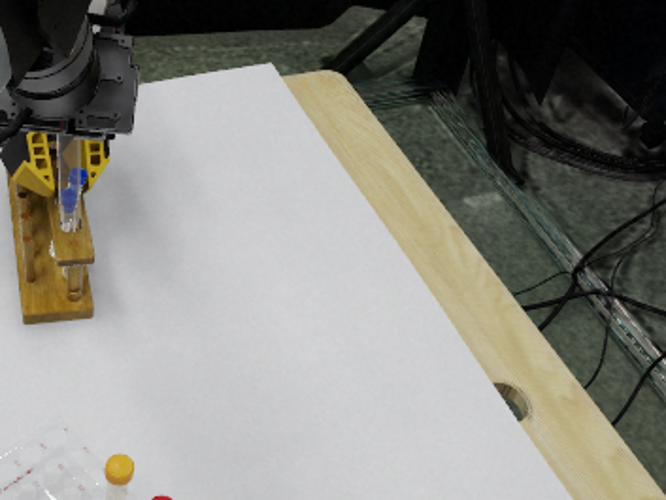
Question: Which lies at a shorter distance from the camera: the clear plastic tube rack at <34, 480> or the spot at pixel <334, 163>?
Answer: clear plastic tube rack at <34, 480>

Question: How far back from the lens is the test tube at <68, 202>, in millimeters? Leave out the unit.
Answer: 716

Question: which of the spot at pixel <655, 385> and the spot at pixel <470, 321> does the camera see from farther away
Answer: spot at pixel <655, 385>

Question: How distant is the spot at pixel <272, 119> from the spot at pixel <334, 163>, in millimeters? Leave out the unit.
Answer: 100

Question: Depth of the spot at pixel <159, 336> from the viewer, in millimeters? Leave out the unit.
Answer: 945

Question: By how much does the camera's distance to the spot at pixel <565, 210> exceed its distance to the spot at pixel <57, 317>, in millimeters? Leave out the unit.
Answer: 1211

